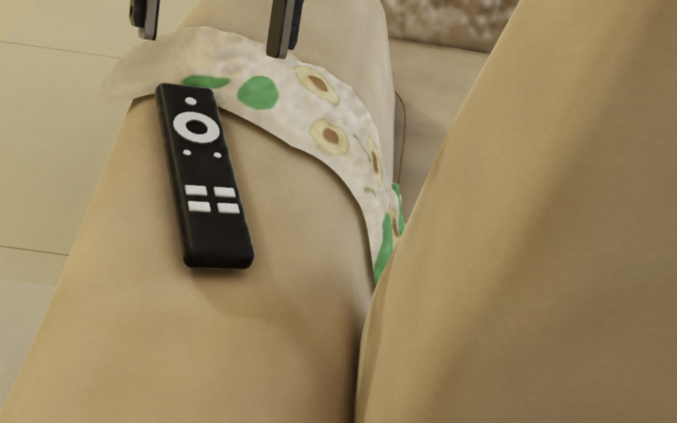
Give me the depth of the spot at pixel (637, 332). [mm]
around 260 millimeters
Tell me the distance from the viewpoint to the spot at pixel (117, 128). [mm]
around 1497 millimeters
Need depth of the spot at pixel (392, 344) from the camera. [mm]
around 375 millimeters
